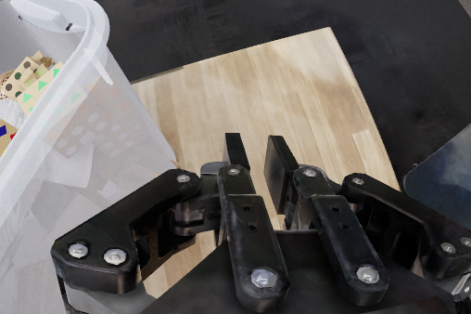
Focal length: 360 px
In the photo, pixel (190, 90) is found to the left of the gripper.
Horizontally, pixel (469, 165) is offset from the gripper to the right.
For the fingertips to be even with pixel (469, 165), the arm must advance 0.20 m.
